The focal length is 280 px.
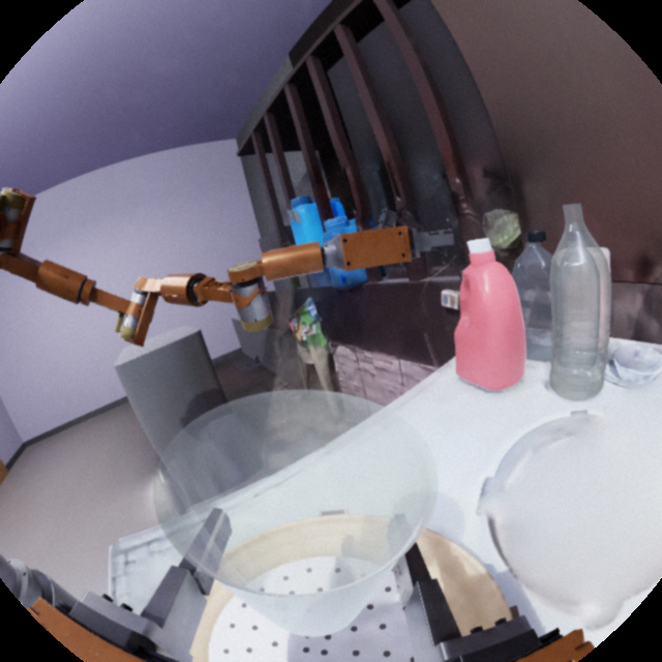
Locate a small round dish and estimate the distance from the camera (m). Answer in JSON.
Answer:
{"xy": [633, 357], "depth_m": 0.318}

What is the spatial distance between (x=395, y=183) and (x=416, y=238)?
2.081 ft

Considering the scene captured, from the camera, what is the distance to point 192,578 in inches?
2.54

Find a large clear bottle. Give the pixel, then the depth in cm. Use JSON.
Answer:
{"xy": [579, 368], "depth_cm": 30.1}

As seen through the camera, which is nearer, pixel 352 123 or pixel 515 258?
pixel 515 258

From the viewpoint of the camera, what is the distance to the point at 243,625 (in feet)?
0.418

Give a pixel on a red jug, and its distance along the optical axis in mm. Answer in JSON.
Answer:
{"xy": [491, 353], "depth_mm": 398}

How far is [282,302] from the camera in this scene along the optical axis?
1.959 meters

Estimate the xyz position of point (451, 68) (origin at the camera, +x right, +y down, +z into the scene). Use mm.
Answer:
(347, -756, 518)

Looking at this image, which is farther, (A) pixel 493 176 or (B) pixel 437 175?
(B) pixel 437 175

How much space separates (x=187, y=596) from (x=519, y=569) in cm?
27.2

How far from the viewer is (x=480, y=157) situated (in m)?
0.610

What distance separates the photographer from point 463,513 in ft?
0.795

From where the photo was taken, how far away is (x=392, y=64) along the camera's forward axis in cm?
64.7

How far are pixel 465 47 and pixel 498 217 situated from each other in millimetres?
495

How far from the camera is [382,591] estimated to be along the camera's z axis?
147 mm

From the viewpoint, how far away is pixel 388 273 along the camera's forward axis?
43.66 inches

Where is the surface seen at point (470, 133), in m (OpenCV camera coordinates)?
(0.390, -0.552, 0.597)

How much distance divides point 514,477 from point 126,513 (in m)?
1.890

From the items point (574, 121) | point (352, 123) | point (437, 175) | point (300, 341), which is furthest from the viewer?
point (300, 341)
